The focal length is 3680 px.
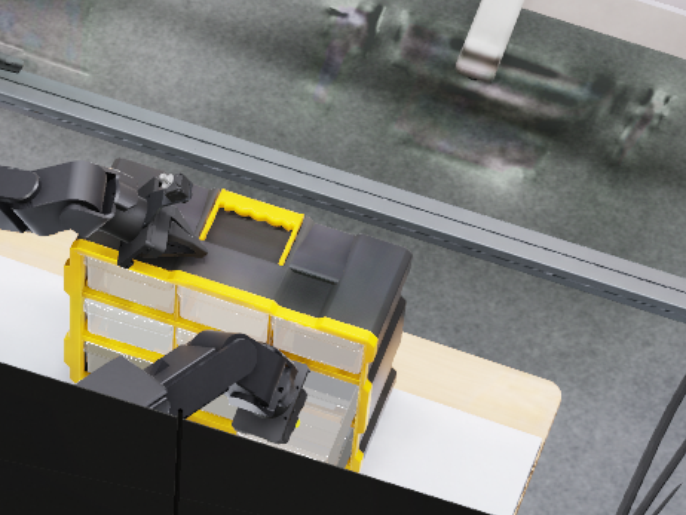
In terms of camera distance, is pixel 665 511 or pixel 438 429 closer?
pixel 438 429

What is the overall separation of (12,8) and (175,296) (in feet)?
4.951

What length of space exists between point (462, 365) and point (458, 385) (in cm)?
3.1

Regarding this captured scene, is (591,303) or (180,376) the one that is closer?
(180,376)

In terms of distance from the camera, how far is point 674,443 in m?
5.501

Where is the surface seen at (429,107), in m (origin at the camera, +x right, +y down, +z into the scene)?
(0.138, -0.238, 5.843)

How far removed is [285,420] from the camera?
441.7 cm

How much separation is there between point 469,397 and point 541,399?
9.3 centimetres

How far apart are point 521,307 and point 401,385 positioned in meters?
0.859

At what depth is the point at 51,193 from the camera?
438.0cm

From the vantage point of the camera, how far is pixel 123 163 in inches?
179.52

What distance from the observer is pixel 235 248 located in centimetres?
451.4

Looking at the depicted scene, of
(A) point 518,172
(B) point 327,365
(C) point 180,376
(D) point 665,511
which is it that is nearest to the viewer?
(C) point 180,376

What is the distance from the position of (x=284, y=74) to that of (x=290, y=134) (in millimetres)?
119

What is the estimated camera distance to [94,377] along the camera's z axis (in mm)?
4186

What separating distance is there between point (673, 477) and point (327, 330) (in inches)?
46.12

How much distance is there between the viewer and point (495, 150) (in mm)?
5801

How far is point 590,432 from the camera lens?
5.503 m

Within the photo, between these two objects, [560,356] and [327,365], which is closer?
[327,365]

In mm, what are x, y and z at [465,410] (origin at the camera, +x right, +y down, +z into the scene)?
(159, 199, 4780)

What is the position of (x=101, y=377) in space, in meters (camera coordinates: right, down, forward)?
(-0.274, 0.137, 4.187)

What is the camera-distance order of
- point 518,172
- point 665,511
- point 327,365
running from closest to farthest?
point 327,365 < point 665,511 < point 518,172

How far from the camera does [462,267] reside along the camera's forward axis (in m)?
5.665
